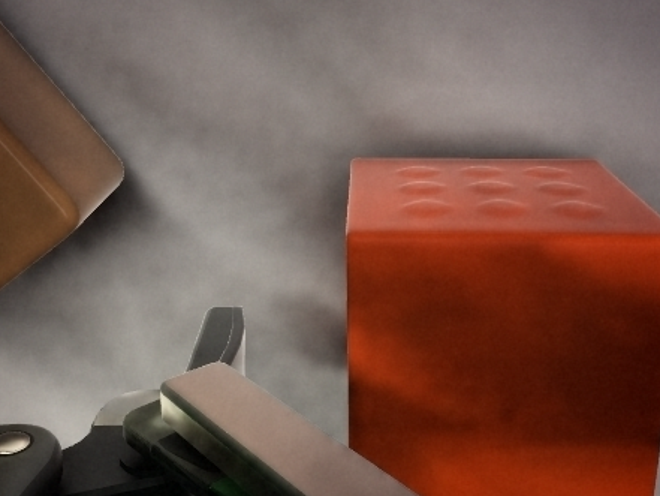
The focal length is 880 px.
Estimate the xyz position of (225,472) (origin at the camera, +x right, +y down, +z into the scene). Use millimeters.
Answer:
(-12, 25, 99)

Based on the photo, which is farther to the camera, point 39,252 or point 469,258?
point 39,252

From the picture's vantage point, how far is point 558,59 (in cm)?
18.5

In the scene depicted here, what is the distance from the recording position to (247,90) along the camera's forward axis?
0.19m

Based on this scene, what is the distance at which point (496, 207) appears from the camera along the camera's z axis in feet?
0.50

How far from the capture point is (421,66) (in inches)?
7.34

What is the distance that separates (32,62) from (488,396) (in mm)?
115

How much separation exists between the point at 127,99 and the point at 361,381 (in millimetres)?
84

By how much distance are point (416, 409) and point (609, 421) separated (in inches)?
1.28

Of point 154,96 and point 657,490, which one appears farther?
point 657,490

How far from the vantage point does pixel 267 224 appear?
0.20 m

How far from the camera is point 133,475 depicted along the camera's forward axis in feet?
0.37

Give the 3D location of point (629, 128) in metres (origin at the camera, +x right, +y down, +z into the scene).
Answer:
(0.064, -0.026, 0.189)

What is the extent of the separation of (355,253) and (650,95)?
0.09 metres

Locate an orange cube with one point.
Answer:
[476, 300]

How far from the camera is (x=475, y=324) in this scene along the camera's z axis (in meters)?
0.14

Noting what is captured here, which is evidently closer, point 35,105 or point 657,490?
point 35,105

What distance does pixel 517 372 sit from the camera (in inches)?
5.81
